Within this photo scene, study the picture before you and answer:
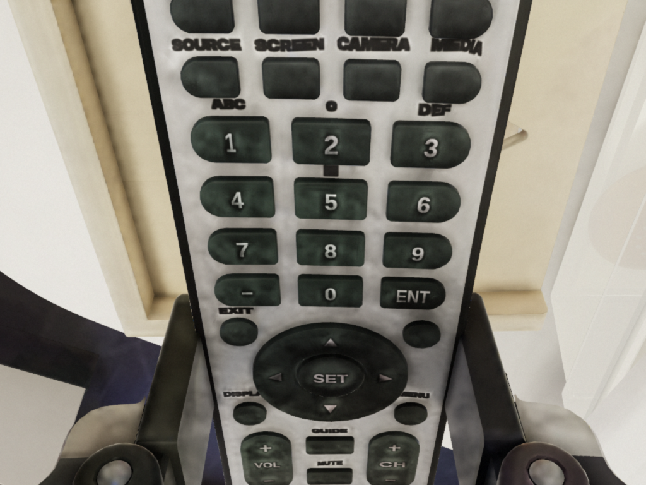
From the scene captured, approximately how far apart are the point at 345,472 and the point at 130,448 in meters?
0.065

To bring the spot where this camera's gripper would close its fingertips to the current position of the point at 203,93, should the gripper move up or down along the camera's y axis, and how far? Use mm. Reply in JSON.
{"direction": "up", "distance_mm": 35}

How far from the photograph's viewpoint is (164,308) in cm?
21.1

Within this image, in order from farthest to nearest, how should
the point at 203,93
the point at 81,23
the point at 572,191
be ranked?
the point at 572,191
the point at 81,23
the point at 203,93

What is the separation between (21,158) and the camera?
0.336m

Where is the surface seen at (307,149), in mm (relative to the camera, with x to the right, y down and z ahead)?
(-2, -13, 89)

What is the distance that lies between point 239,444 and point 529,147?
0.109m

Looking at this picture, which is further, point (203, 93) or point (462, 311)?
point (462, 311)

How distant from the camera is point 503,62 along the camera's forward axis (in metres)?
0.082

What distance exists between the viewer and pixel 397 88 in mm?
83

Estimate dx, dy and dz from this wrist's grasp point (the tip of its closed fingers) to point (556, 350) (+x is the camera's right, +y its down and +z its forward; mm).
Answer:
(159, 58, 309)

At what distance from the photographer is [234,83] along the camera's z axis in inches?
3.27

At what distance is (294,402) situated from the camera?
12.9 centimetres

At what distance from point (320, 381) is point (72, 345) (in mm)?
1637

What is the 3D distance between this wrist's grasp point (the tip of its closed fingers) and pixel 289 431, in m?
0.026

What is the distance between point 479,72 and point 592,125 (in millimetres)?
270

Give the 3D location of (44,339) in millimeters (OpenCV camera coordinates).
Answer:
(-686, 239, 1591)

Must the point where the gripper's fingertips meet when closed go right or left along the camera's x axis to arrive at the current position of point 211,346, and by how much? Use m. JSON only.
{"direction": "left", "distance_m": 0.022}

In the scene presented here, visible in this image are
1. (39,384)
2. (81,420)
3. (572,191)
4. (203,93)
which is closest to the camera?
(203,93)

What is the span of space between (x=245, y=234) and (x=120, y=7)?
0.081 meters

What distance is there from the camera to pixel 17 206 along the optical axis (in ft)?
1.173

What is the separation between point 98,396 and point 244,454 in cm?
177.3

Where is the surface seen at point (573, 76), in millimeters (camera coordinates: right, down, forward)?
(63, -42, 163)

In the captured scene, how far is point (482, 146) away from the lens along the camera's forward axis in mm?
90

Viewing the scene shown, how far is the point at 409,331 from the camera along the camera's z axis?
0.114 m

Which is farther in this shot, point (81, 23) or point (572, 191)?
point (572, 191)
